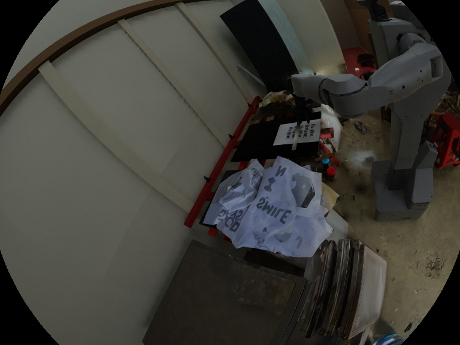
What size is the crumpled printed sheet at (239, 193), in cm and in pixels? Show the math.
Actual span ~ 18.7 cm
Opposite edges: (221, 204), (252, 187)
Span in the image = sqrt((252 - 221)**2 + (204 - 187)**2) = 35 px
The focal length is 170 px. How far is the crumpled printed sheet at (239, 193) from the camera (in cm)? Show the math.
Distance from the camera = focal length * actual span / span in the image = 170 * 18.7 / 35 = 90.8 cm
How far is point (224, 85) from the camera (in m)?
1.393
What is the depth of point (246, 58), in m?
1.691
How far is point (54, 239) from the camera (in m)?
0.448
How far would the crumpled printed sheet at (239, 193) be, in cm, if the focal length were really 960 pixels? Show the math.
Distance from the camera = focal length * actual span / span in the image = 960 * 18.7 / 35 = 512.9 cm
